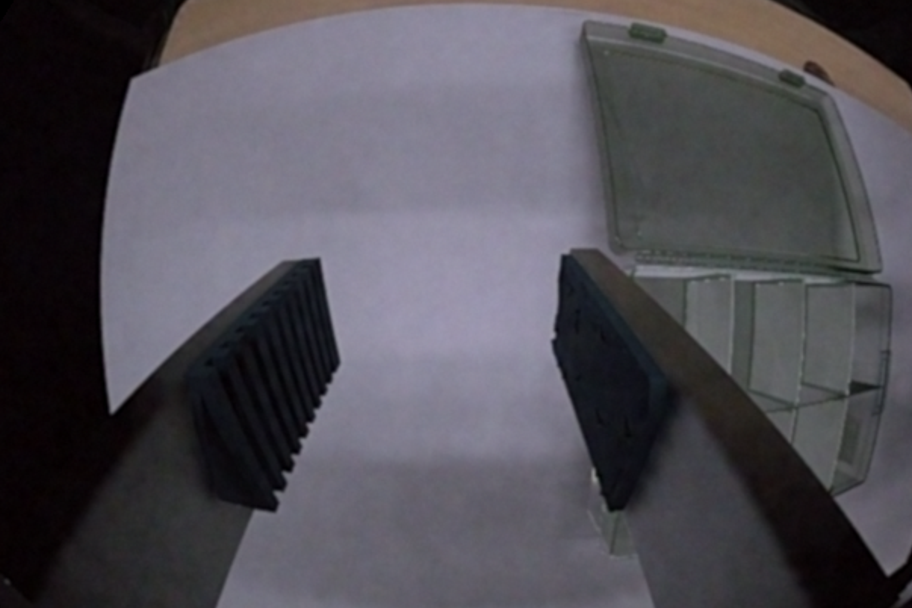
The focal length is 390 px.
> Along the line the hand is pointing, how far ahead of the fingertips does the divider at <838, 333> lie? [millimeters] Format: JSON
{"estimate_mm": 56}
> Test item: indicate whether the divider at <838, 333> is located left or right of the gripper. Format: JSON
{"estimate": "right"}
